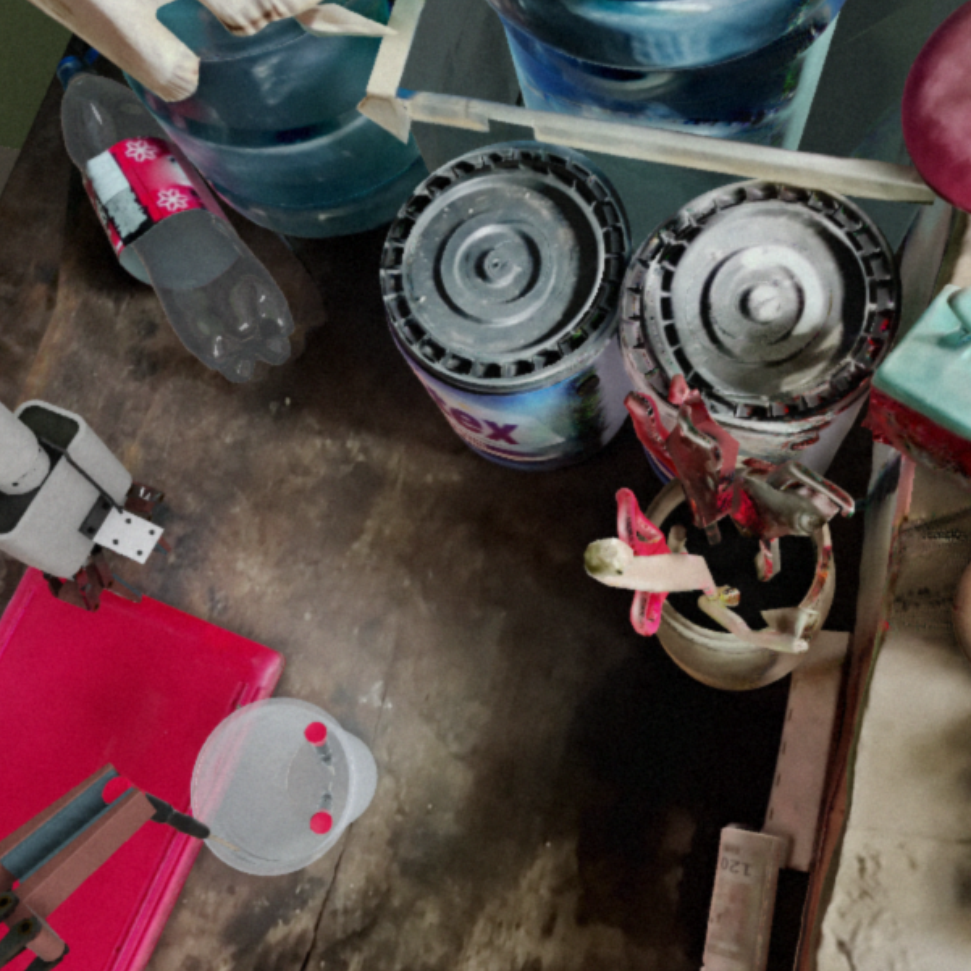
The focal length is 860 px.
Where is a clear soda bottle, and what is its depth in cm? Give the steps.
Position in the image: (170, 236)
Opposite edges: (68, 88), (259, 359)
Span in the image = √((259 - 68)² + (359 - 88)²) = 332 px
Actual span ≈ 28.7 cm
Depth = focal length · actual span / span in the image = 860 · 28.7 / 332 = 74.3 cm
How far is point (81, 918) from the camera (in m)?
0.658
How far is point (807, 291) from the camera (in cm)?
51.7
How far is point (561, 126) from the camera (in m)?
0.539
